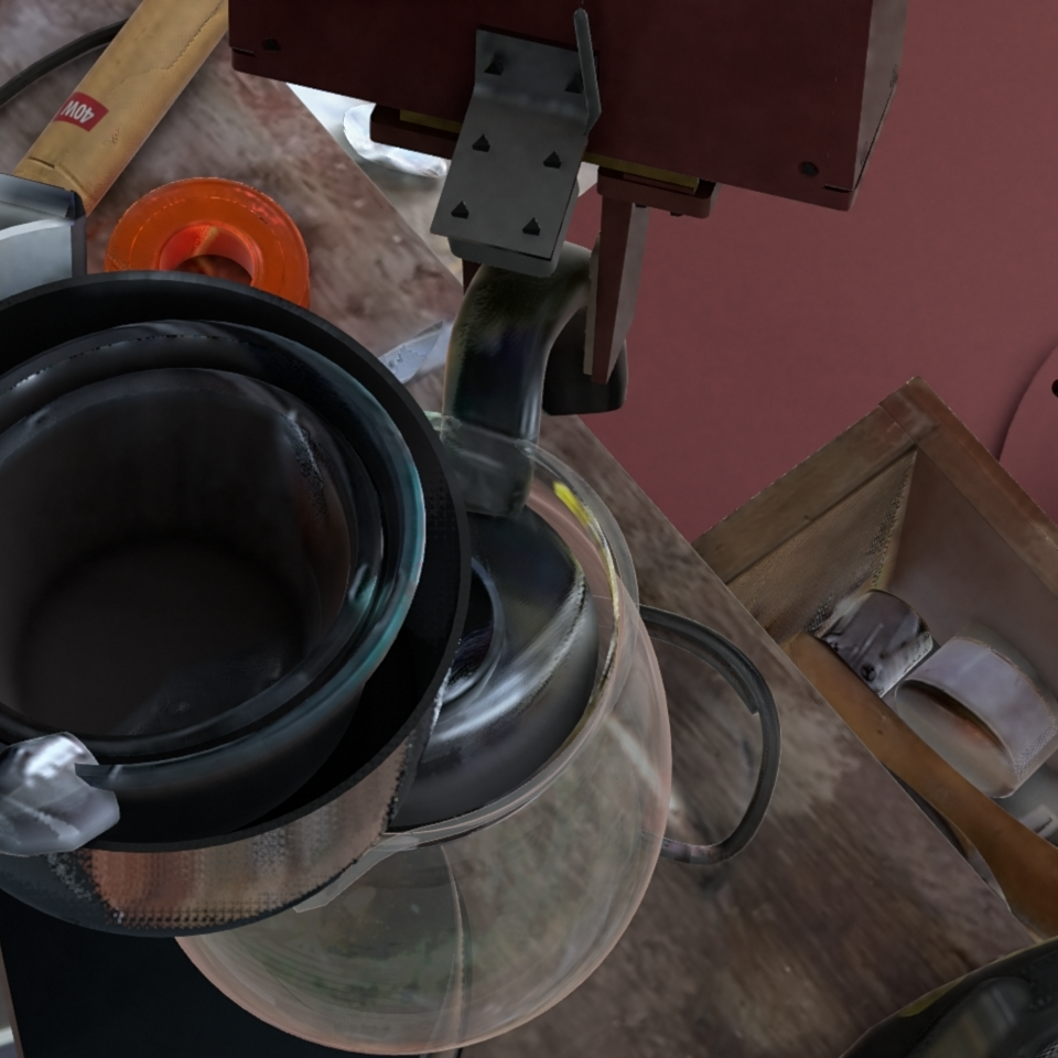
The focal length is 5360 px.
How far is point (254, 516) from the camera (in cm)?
112.3
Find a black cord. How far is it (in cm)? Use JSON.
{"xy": [3, 93], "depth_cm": 140.8}
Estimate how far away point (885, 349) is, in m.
2.018
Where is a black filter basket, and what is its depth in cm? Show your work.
Location: (141, 623)
Opposite edges: (51, 348), (263, 814)
Apparent size = sqrt((263 - 51)^2 + (814 - 348)^2) = 512 px
True size ≈ 10.4 cm
Distance = focal length * true size / apparent size = 5360 * 10.4 / 512 = 108.9 cm
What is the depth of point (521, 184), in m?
1.150
